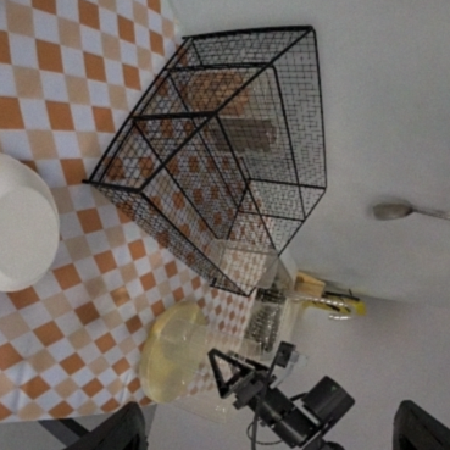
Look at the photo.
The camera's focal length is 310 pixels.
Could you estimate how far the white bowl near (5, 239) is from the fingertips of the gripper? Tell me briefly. I'd put it at 217 mm.
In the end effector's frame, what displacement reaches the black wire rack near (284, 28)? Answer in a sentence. The fingertips need to go 28 mm right, 238 mm up and 372 mm forward.
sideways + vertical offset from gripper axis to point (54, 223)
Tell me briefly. The gripper should go 177 mm left and 27 mm up.
